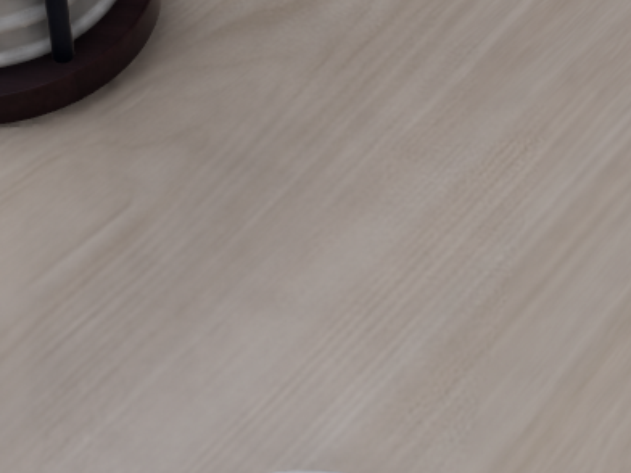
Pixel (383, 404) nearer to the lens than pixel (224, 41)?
Yes
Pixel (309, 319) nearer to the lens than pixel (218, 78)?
Yes
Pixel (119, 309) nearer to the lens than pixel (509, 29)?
Yes
